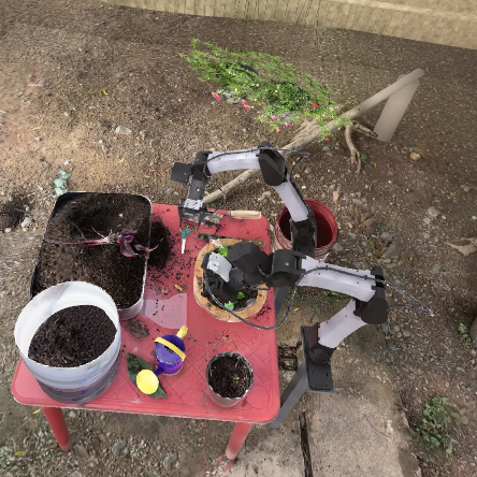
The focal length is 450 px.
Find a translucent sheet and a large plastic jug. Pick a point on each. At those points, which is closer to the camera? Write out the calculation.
Translucent sheet: pixel (171, 308), depth ≈ 147.9 cm
Large plastic jug: pixel (77, 369), depth ≈ 105.5 cm
Depths: 105.5 < 147.9
Answer: large plastic jug
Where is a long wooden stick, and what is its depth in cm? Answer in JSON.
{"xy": [244, 175], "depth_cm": 273.2}
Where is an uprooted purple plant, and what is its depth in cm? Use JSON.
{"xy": [125, 237], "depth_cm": 146.9}
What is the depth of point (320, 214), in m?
2.32
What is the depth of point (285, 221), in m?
2.26
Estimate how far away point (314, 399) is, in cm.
201.6
